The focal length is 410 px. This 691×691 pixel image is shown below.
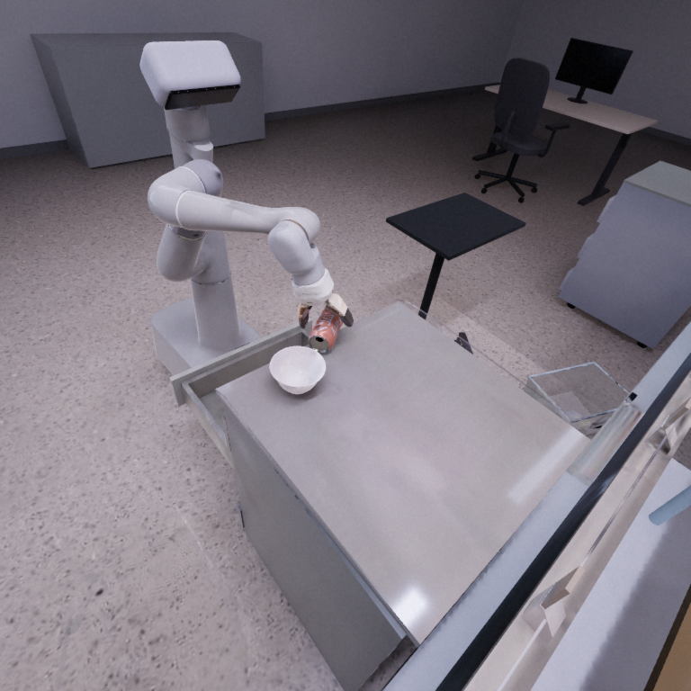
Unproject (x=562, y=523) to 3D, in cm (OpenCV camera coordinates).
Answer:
(65.1, 53.2, 122.9)

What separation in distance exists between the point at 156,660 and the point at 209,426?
71.2 cm

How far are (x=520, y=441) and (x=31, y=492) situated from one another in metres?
1.758

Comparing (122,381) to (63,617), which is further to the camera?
(122,381)

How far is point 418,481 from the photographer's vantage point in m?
0.817

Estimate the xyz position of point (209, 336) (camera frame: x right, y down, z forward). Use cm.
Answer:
(-56.6, -3.5, 170.4)

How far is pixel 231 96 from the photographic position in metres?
1.136

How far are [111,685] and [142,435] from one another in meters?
0.865

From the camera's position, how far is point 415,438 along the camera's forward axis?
0.890 meters

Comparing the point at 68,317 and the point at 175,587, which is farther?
the point at 68,317

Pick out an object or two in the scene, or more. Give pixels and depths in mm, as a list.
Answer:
- white bowl (306,365): 973 mm
- rolling table (434,230): 1785 mm

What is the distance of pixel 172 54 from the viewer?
996mm

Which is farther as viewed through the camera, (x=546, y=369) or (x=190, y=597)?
(x=546, y=369)

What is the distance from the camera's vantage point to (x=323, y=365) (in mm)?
931

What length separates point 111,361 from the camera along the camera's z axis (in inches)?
81.73

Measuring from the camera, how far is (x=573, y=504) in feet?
4.277

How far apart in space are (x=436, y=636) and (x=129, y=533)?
1.129m

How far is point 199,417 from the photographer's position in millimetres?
1409
